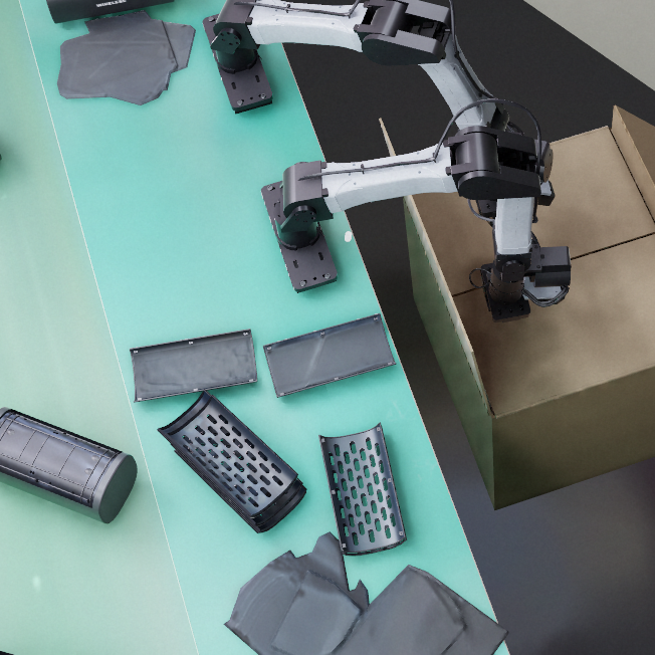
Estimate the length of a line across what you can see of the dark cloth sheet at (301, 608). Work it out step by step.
Actual span: about 16.4 cm
Opposite edges: (254, 651), (346, 570)
Span in the image = sqrt((346 - 254)^2 + (651 - 570)^2) = 123 px
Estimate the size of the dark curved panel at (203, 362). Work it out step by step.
Actual span: about 18.1 cm
Opposite edges: (133, 375), (255, 354)
Span in the image = sqrt((255 - 133)^2 + (375 - 354)^2) = 124 px
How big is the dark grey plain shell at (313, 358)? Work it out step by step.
Actual span: about 18.1 cm
Opposite edges: (270, 371), (387, 338)
Span in the image = sqrt((387 - 270)^2 + (371 - 338)^2) = 122 px
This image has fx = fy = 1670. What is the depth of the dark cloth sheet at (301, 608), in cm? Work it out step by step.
Distance = focal length * actual span / span in the image = 1670 * 16.4 / 123 = 222.7 cm
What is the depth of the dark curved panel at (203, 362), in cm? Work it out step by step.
Distance = focal length * actual span / span in the image = 1670 * 18.1 / 124 = 243.8 cm
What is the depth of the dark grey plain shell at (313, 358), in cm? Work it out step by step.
Distance = focal length * actual span / span in the image = 1670 * 18.1 / 122 = 247.8 cm
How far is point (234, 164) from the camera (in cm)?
267.0
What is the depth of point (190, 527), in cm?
235.2
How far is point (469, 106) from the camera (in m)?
2.414
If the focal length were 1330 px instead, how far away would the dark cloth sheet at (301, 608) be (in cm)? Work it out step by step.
Distance = focal length * actual span / span in the image = 1330 * 16.4 / 123 = 177.3 cm
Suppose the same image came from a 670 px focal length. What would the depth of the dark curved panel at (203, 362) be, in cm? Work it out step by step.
Distance = focal length * actual span / span in the image = 670 * 18.1 / 124 = 97.8 cm
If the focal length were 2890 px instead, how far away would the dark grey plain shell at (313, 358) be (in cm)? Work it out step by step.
Distance = focal length * actual span / span in the image = 2890 * 18.1 / 122 = 428.8 cm
